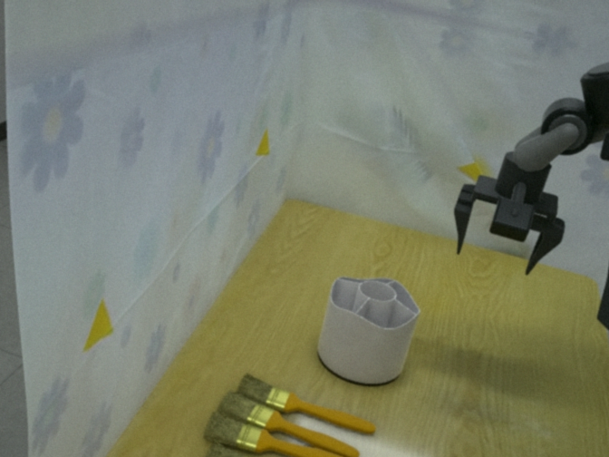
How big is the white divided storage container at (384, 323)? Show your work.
Physical span ≈ 15.9 cm
Edge pixels: (355, 384), (380, 278)
Span in pixels = √((380 − 355)² + (384 − 278)²) = 109 px
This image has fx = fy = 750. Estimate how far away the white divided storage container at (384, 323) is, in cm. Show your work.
Distance from the camera = focal length × physical span ÷ span in pixels = 750 × 15.9 ÷ 109 = 109.4 cm
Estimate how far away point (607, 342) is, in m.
1.214
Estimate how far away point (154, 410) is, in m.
0.913
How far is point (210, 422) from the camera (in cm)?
88.5
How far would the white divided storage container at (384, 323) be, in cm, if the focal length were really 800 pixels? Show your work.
Distance from the camera = focal length × physical span ÷ span in pixels = 800 × 15.9 ÷ 109 = 116.7 cm
